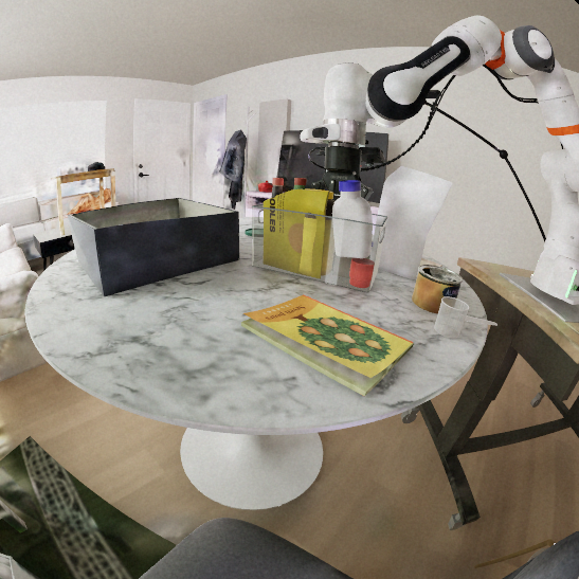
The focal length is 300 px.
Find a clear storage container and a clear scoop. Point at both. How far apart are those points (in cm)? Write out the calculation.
Clear storage container: pixel (335, 254), depth ≈ 51.9 cm
Clear scoop: pixel (451, 323), depth ≈ 37.1 cm
Offset in the image plane ≈ 18.4 cm
Depth offset = 51.9 − 37.1 = 14.8 cm
Distance = √(offset in the image plane² + depth offset²) = √(18.4² + 14.8²) = 23.6 cm
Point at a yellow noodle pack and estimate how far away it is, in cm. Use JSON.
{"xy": [293, 203], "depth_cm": 52.7}
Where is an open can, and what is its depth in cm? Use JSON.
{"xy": [424, 292], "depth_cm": 45.7}
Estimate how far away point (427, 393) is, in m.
0.277
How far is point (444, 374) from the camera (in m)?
0.305
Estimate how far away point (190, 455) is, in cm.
95.4
